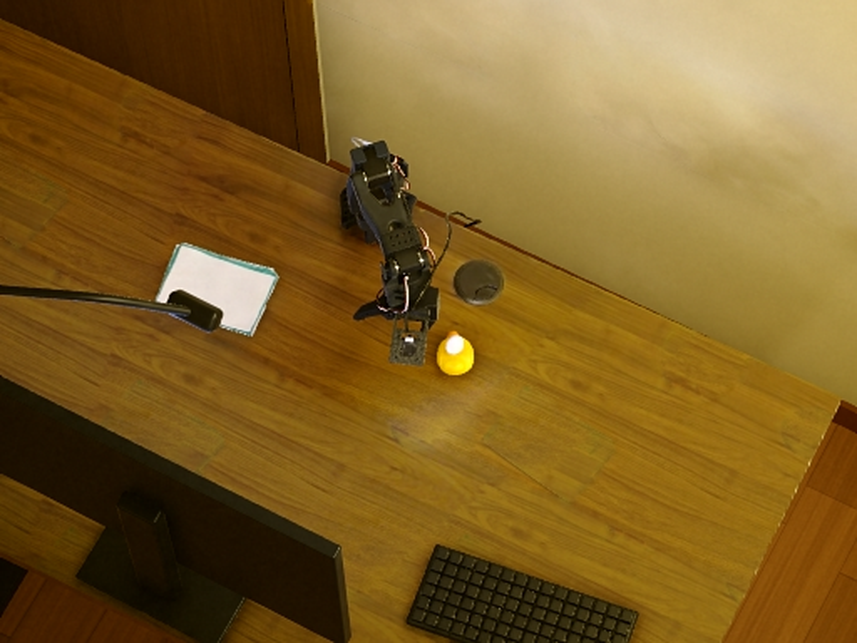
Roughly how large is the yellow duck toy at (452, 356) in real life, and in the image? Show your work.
Actual size ~ 5.3 cm
Edge pixels: (441, 368), (468, 341)
Size in pixels = sqrt((468 - 441)**2 + (368 - 341)**2) = 38 px
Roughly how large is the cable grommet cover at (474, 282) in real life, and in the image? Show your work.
Actual size ~ 7.0 cm
Edge pixels: (454, 282), (503, 282)
Size in pixels = 503 - 454 = 49 px
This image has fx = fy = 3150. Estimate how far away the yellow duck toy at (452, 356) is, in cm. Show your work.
Depth = focal length * actual size / size in pixels = 3150 * 5.3 / 38 = 439.3 cm
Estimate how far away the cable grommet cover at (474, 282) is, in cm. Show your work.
Depth = focal length * actual size / size in pixels = 3150 * 7.0 / 49 = 450.0 cm
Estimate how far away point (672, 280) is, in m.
5.413
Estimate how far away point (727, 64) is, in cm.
469.0
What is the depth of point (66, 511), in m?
4.294
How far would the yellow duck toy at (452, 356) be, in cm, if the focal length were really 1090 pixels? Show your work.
Depth = focal length * actual size / size in pixels = 1090 * 5.3 / 38 = 152.0 cm
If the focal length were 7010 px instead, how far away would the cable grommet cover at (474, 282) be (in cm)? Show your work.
Depth = focal length * actual size / size in pixels = 7010 * 7.0 / 49 = 1001.4 cm
